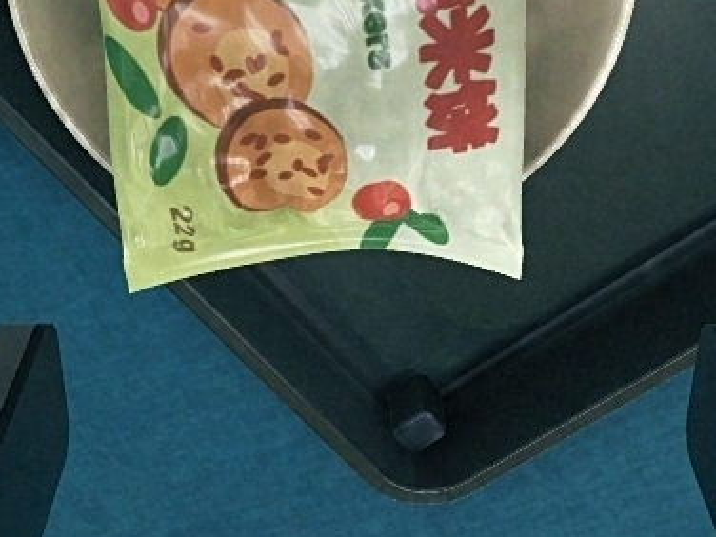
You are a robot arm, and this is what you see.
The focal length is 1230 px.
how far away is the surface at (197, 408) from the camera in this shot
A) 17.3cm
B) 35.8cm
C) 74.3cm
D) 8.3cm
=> B) 35.8cm
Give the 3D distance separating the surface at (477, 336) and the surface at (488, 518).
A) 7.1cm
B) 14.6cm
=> A) 7.1cm
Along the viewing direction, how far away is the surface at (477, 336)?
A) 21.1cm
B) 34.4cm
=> B) 34.4cm
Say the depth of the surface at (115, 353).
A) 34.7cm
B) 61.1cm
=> A) 34.7cm
